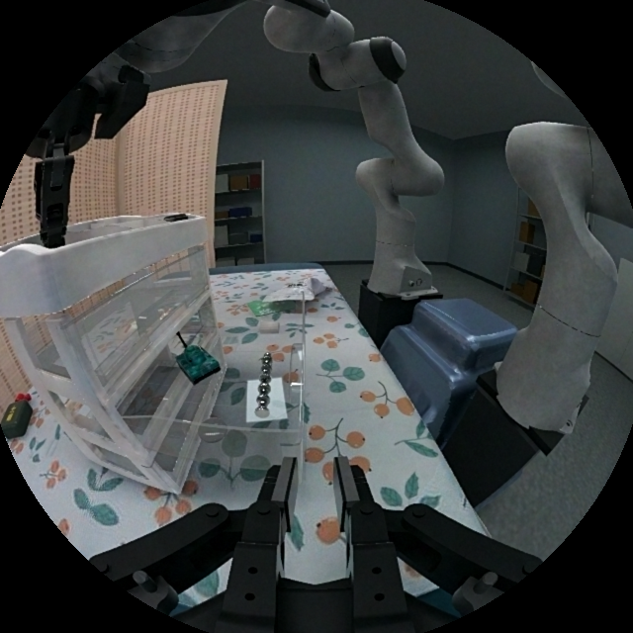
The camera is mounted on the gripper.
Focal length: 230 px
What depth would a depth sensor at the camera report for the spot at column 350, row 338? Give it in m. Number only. 0.415
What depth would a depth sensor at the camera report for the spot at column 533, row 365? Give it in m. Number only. 0.191
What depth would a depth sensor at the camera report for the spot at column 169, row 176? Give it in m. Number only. 0.772
